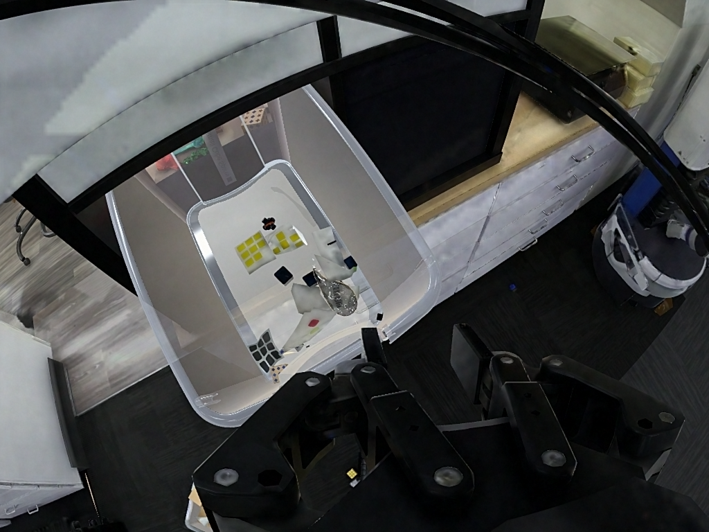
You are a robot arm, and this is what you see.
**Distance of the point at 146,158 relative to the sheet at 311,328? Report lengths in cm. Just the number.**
35.4

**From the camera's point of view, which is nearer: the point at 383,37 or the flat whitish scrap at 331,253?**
point at 383,37

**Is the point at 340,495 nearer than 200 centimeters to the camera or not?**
yes

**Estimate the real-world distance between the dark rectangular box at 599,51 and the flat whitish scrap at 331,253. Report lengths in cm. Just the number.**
92.0

